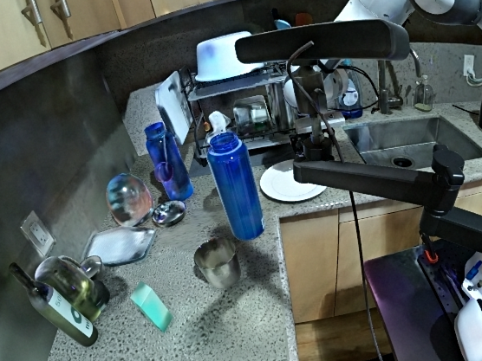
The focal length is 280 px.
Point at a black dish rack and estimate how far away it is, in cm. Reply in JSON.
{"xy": [245, 84], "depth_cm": 97.2}
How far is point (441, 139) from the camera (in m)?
1.09
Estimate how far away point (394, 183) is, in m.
0.19
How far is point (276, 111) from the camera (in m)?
0.98
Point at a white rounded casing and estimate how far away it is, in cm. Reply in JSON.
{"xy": [472, 334], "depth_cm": 35.0}
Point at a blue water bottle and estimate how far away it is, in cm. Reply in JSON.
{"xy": [244, 204], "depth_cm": 65.3}
